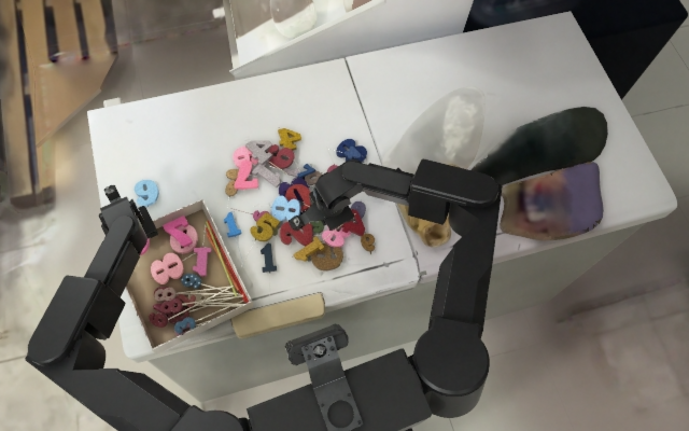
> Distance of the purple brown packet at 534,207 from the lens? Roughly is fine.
about 5 ft
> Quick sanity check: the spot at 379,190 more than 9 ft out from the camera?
no
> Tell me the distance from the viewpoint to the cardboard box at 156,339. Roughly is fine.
about 5 ft
